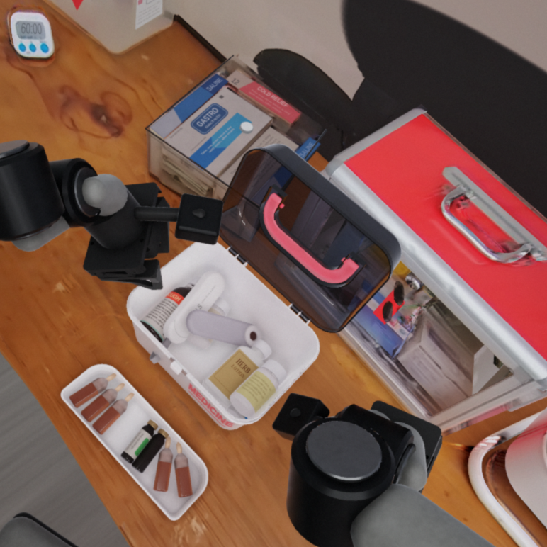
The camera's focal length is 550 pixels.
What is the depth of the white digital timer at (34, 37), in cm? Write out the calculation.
True size ≈ 7.0 cm
Endpoints: (13, 41), (52, 34)
Size in pixels = sqrt((52 - 13)^2 + (41 - 34)^2) = 40 px
Depth = focal length * true size / size in pixels = 550 * 7.0 / 40 = 96.2 cm
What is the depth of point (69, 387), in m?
0.696
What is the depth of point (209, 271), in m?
0.763
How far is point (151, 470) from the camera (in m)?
0.679
